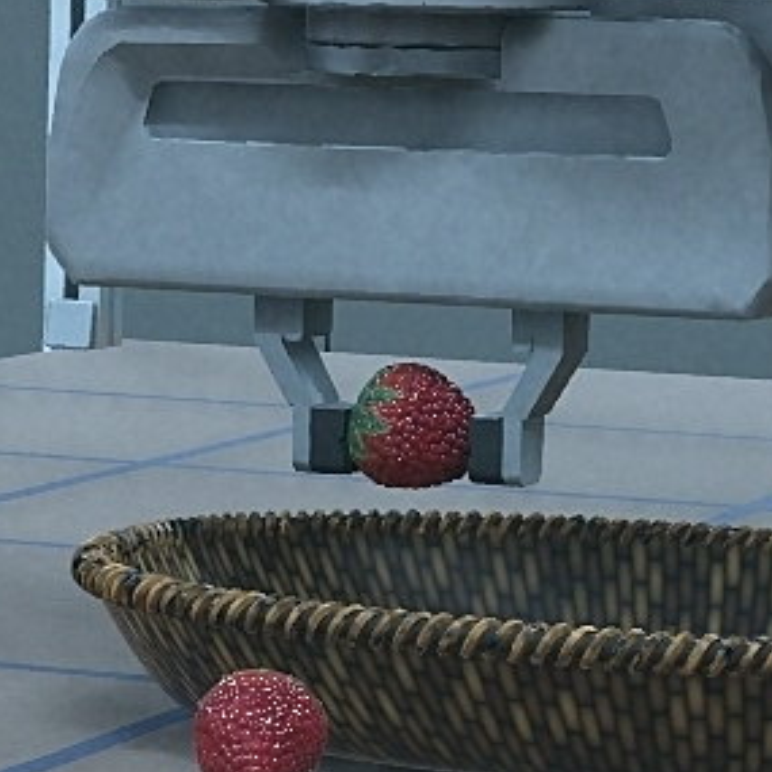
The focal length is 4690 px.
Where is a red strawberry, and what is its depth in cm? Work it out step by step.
Position in the image: (418, 404)
Edges: (408, 487), (416, 363)
Apparent span = √((416 - 408)² + (487 - 363)²) = 124 px
Real span ≈ 3.2 cm
Distance = focal length · real span / apparent span = 4690 · 3.2 / 124 = 121.0 cm
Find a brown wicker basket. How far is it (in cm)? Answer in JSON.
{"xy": [591, 648], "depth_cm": 109.5}
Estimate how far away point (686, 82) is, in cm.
116.0
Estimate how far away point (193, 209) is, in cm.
121.6
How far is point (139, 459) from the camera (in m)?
1.824
